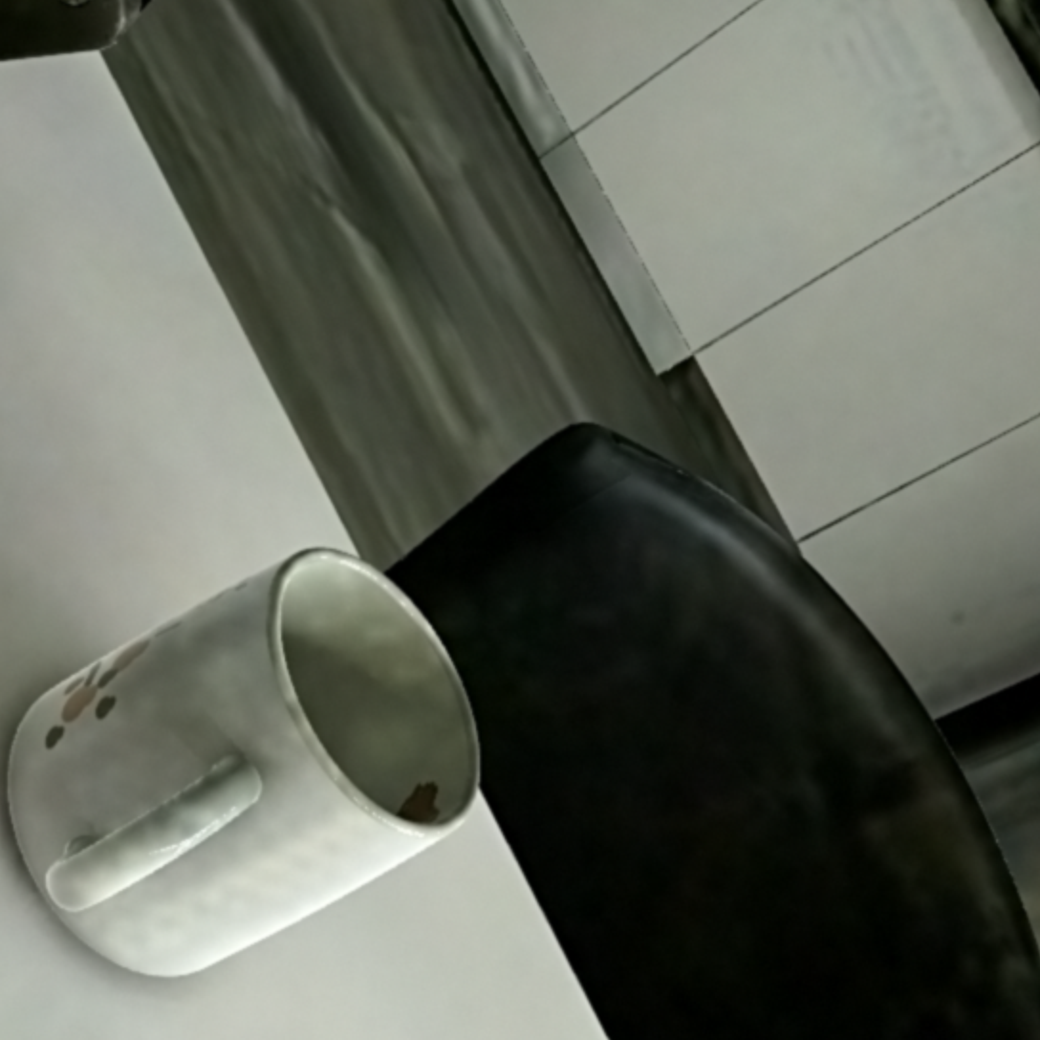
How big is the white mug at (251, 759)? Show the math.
Actual size ≈ 13.5 cm
Edges: (34, 880), (445, 652)
Apparent size = √((445 - 34)² + (880 - 652)²) = 470 px
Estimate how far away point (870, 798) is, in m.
0.943
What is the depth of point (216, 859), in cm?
46.9
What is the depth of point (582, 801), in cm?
98.5
